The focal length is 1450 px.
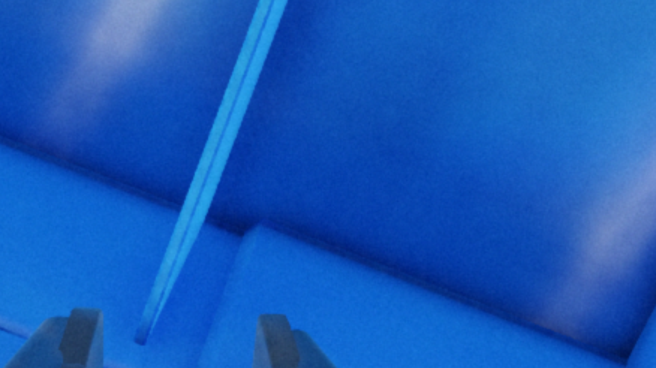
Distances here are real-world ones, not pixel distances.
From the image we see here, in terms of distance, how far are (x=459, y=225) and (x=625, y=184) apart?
2.9cm

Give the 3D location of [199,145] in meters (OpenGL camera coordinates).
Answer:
(-0.023, 0.007, -0.258)

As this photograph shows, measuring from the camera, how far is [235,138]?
25.7 centimetres

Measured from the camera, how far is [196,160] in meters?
0.258

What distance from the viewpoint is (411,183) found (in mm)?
257

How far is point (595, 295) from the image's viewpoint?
0.261 m

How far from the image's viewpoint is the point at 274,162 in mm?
258

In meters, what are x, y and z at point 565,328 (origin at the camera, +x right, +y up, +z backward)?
(0.042, -0.026, -0.264)

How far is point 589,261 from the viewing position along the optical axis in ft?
0.852

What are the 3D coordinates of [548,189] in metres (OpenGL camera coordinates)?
(0.038, -0.001, -0.256)

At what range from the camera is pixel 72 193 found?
250 millimetres

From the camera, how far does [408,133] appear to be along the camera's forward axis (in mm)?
255

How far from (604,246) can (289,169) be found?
57mm

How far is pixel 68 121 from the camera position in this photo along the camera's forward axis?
0.846 feet

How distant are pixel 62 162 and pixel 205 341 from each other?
6.0 centimetres
